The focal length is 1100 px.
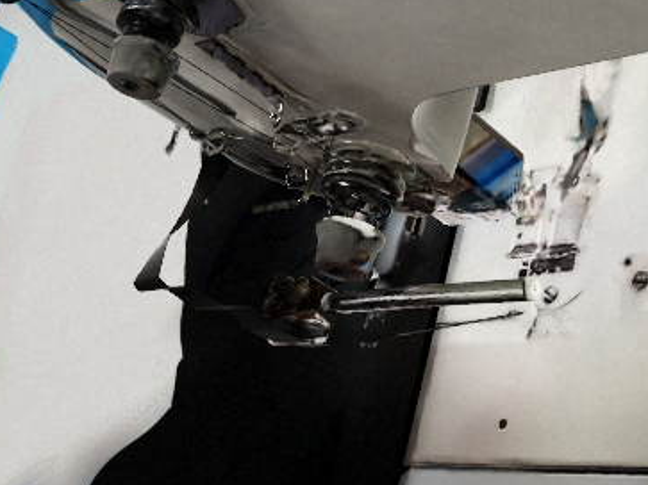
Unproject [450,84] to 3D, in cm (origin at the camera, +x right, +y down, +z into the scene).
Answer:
(2.9, -3.6, 25.0)

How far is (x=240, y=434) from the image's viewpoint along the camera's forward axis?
477mm

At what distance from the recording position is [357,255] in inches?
11.31

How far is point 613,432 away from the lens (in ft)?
1.169

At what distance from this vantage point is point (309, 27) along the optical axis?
0.243m

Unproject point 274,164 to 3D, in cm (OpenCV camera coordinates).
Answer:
(-1.4, -2.3, 33.4)

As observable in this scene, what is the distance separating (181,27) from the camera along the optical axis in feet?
0.811

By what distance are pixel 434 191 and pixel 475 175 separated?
15 mm

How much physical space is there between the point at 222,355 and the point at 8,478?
143mm

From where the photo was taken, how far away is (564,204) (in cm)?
41.4

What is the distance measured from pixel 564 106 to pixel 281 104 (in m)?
0.196

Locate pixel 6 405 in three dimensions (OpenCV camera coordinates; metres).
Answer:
(-0.157, 0.081, 0.616)

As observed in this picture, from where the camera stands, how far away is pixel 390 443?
1.365ft

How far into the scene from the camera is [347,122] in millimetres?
281

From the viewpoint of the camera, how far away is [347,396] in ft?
1.451
